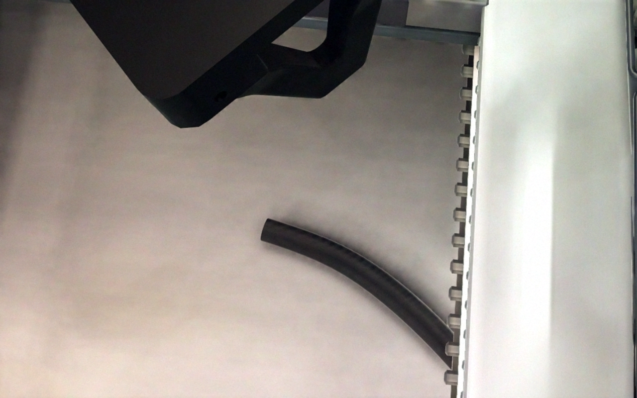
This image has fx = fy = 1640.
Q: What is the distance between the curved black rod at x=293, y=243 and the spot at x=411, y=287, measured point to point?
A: 1.8 inches
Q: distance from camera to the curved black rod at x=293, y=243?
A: 22.9 inches
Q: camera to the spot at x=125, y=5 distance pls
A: 11.0 inches
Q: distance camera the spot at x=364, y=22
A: 14.0 inches
